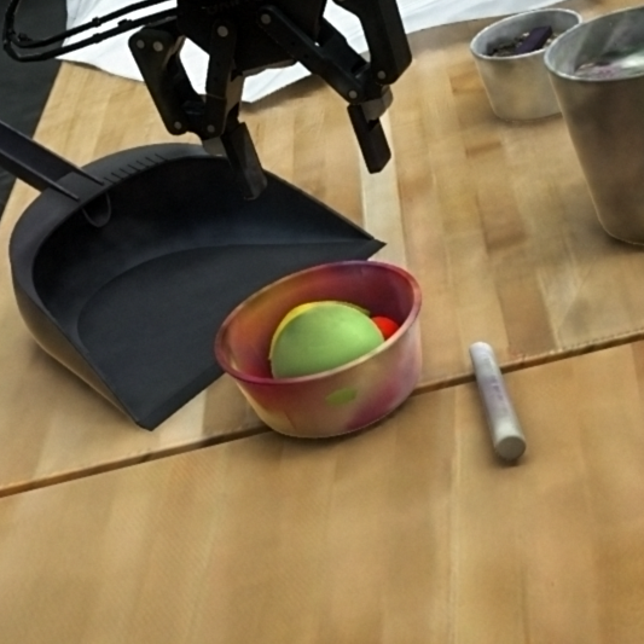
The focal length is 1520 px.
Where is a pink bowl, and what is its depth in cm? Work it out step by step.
Pixel: (384, 367)
Opposite edges: (235, 381), (419, 320)
Span in pixels = √((419 − 235)² + (381 − 320)²) = 194 px
True span ≈ 10.5 cm
Distance = focal length × true span / span in pixels = 1520 × 10.5 / 194 = 82.3 cm
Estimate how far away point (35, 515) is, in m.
0.87
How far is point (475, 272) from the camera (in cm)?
95.2
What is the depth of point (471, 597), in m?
0.70
